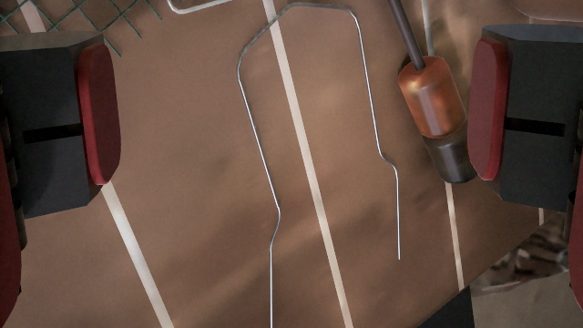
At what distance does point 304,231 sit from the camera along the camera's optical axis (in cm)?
29.7

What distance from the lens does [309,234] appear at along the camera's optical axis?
0.299m

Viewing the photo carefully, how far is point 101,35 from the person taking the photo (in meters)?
0.158

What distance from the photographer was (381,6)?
29.0 centimetres

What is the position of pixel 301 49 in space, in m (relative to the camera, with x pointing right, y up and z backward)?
(0.005, 0.053, -0.268)

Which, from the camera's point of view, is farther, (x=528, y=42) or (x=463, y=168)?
(x=463, y=168)

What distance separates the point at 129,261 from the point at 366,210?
0.134 meters

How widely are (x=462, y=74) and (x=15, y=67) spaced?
27.0 cm

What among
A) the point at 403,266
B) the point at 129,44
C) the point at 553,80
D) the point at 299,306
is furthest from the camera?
the point at 403,266

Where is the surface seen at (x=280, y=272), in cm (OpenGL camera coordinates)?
(-0.6, -5.5, -29.4)

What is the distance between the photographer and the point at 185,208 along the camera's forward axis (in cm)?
25.2

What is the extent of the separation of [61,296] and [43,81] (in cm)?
13.0

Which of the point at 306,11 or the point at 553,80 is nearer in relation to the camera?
the point at 553,80

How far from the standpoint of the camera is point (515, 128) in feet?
0.439

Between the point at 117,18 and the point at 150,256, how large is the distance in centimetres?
10.0

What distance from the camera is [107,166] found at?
5.84 inches

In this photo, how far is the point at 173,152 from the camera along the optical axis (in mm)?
243

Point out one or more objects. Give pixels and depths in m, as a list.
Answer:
- screwdriver [423,82]: 0.290 m
